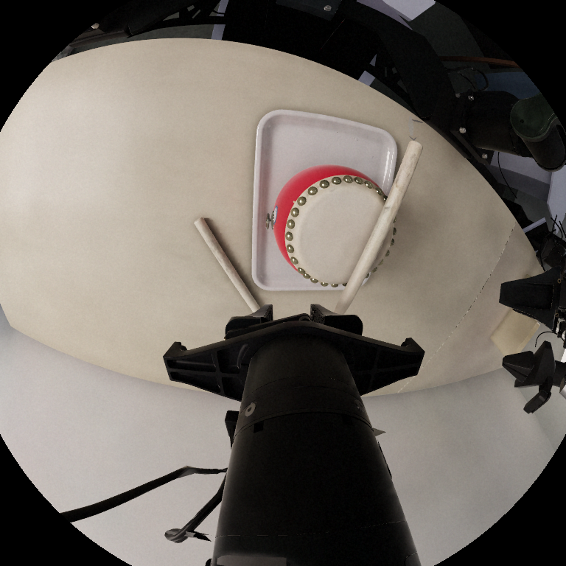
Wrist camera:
the wooden drumstick located at <228, 264> z distance from camera (cm):
31.3
the point at <286, 368> depth (from camera) (cm):
8.5
the red drum located at <323, 196> vs the point at <179, 385> nearer:
red drum located at <323, 196>
the point at <365, 392> range from camera (cm):
12.3
nearer to lens (the point at <281, 361> / the point at <158, 322>):
point at <281, 361>
nearer of the point at <172, 171> and the point at <365, 424>:
point at <365, 424>
